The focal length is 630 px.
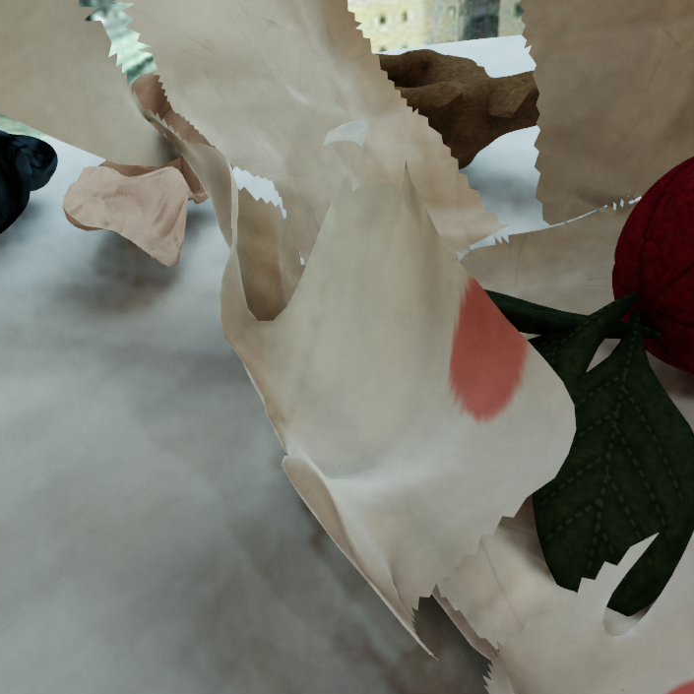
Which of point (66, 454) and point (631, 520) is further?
point (66, 454)

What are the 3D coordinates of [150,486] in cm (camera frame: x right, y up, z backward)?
(-7.2, -5.1, -22.2)

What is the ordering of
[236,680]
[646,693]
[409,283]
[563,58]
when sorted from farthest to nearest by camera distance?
[563,58] > [409,283] > [236,680] > [646,693]

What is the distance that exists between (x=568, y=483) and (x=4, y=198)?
1.309 ft

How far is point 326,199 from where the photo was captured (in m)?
0.304

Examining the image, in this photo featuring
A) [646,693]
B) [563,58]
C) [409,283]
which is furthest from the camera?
[563,58]

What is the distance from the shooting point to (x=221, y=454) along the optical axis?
0.234 meters

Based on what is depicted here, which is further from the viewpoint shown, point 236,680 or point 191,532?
point 191,532

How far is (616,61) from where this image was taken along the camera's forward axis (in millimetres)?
315

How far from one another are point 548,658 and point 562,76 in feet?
0.873

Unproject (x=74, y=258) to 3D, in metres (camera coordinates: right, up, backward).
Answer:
(-0.174, 0.056, -0.393)

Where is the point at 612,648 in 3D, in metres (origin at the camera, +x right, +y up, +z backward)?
(0.051, -0.058, -0.123)

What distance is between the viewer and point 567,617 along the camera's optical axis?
0.417 feet

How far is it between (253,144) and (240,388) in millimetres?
108

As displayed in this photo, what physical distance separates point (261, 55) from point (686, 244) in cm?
20.6

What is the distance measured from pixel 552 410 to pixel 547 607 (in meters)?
0.053

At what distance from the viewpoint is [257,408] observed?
10.05 inches

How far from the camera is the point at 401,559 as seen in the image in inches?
5.66

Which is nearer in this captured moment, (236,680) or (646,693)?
(646,693)

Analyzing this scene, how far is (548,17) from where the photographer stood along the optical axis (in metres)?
0.302

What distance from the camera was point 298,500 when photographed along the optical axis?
21.2cm

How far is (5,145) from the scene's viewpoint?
38.7 cm

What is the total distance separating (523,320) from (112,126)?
0.140 meters
